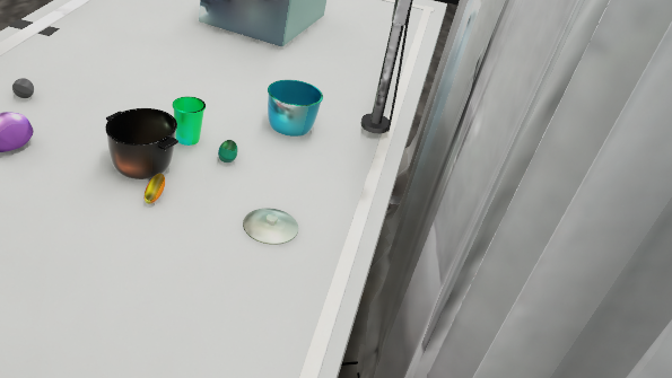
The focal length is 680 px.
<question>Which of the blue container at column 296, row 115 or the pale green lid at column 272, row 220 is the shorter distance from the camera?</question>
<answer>The closer one is the pale green lid.</answer>
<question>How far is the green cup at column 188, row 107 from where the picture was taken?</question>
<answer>Approximately 1.27 metres.</answer>
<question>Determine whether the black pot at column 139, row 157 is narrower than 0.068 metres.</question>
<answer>No</answer>
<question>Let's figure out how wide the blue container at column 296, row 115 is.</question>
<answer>Around 0.10 metres across.</answer>
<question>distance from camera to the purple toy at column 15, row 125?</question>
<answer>That's 1.14 metres.</answer>
